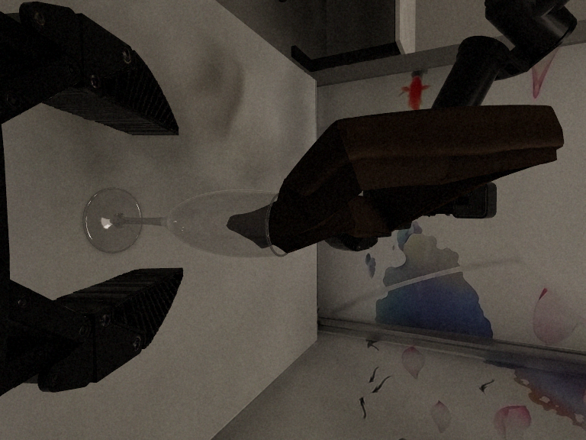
In the gripper frame, the brown cloth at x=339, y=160's up/down displacement from the approach line is 2cm up.
Lining the jaws up with the spot at x=116, y=261 requires a translation of 15cm to the left and 7cm down.
Getting the TCP in line with the spot at x=64, y=426 takes 17cm to the left and 22cm down.
Lining my fingers up with the brown cloth takes a sideways move of 10cm to the right.
